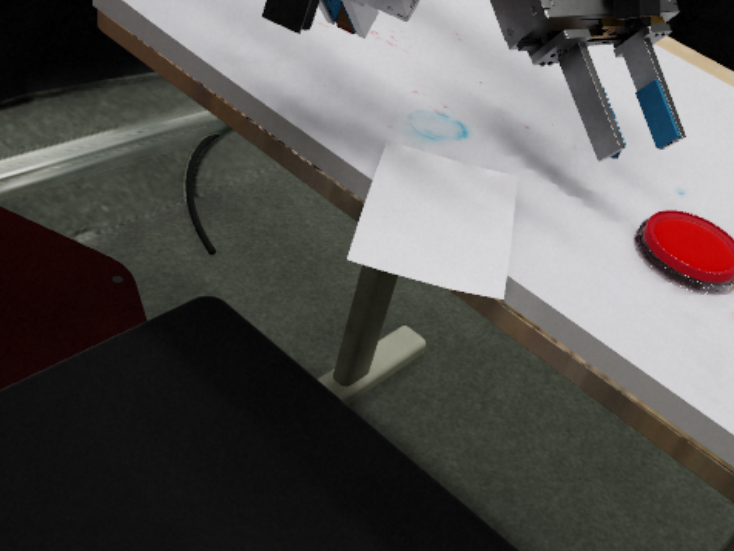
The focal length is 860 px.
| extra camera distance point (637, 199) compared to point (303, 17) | 146 millimetres |
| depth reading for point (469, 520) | 629 millimetres |
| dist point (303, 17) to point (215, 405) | 297 millimetres |
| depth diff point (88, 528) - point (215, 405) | -100 millimetres |
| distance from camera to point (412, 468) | 657 millimetres |
